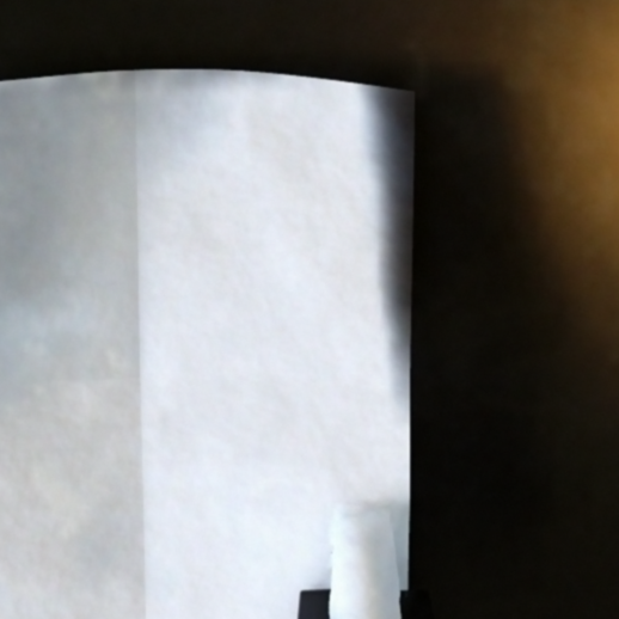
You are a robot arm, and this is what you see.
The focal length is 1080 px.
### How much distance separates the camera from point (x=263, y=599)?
about 16 centimeters

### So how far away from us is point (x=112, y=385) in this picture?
about 16 centimeters

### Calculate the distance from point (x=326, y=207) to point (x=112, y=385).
about 4 centimeters

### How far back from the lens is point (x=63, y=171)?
about 15 centimeters

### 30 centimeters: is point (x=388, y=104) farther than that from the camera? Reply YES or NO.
NO

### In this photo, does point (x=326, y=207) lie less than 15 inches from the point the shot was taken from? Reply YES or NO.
YES

